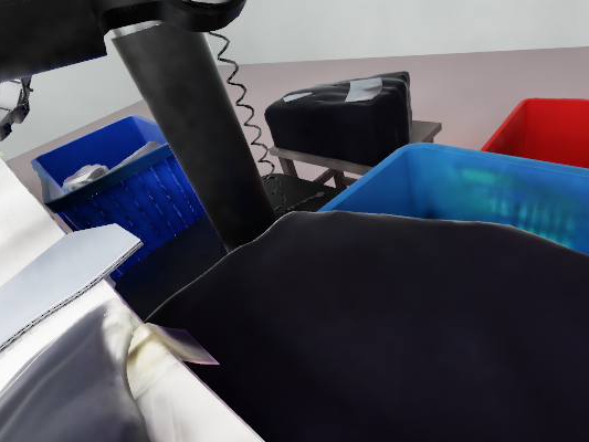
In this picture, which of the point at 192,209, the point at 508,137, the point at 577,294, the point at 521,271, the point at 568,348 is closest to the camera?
the point at 568,348

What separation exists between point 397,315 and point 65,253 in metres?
0.358

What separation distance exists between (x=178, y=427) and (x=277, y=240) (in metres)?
0.296

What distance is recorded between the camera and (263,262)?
445 millimetres

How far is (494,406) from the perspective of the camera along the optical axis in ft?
0.767

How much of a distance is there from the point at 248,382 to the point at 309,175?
5.550 feet

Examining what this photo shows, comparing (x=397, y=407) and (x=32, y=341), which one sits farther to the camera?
(x=32, y=341)

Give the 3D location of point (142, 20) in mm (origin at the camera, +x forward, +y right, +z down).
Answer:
(190, -83, -110)

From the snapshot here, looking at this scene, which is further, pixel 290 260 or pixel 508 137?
pixel 508 137

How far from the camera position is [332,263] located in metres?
0.390

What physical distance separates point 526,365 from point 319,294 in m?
0.187

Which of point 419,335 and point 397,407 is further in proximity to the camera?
point 419,335

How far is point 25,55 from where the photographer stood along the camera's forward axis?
0.157 metres

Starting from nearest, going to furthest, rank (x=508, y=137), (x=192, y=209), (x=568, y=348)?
(x=568, y=348) < (x=192, y=209) < (x=508, y=137)

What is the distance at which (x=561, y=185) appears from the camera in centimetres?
47.4

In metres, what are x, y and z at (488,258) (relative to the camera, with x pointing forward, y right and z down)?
(0.346, 0.206, 0.039)

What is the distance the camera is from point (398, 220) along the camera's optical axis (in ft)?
1.481

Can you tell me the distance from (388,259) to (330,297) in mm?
85

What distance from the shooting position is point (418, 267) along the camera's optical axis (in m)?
0.354

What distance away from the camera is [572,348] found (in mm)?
256

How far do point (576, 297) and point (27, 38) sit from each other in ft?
1.342

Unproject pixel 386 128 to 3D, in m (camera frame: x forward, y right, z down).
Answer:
(0.869, 0.241, -0.241)

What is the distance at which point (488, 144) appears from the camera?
1.119 meters
